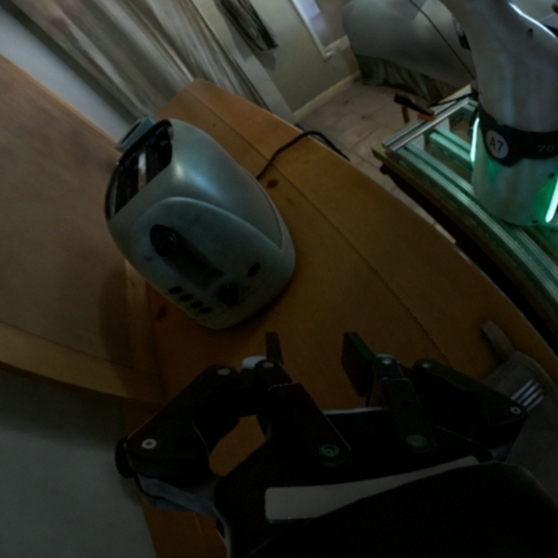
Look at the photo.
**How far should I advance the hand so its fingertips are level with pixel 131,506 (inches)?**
2.9 inches

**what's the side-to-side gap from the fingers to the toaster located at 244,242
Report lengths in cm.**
left 4.3 centimetres

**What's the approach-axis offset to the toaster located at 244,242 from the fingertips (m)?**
0.124 metres

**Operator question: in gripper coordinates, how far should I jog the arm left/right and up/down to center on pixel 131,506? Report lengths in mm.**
left 202 millimetres, down 302 millimetres

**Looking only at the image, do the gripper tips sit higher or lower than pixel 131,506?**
higher

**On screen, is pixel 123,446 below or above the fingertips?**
below

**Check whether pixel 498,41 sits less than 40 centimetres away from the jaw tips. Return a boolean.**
true

